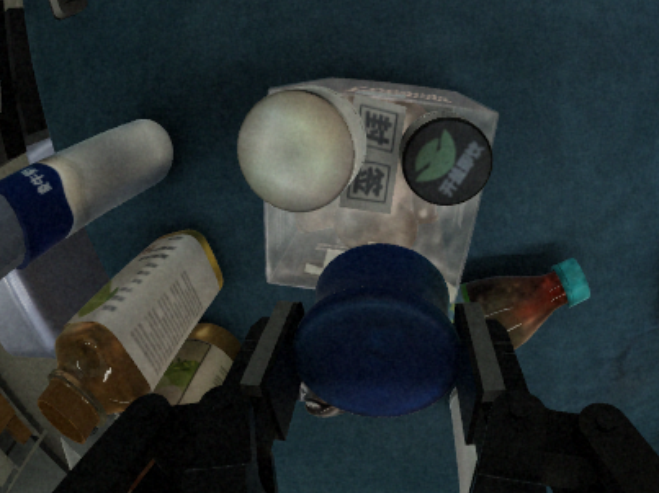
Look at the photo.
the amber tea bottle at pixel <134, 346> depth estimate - 19.5 cm
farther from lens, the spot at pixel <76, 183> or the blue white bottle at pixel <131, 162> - the blue white bottle at pixel <131, 162>
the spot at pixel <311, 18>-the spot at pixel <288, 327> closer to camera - the spot at pixel <288, 327>
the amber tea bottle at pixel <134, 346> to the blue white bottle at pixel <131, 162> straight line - 11.1 cm
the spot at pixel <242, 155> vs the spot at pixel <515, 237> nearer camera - the spot at pixel <242, 155>
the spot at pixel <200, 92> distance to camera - 24.3 cm
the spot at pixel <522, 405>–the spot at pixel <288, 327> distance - 6.2 cm
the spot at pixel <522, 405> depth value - 6.3 cm
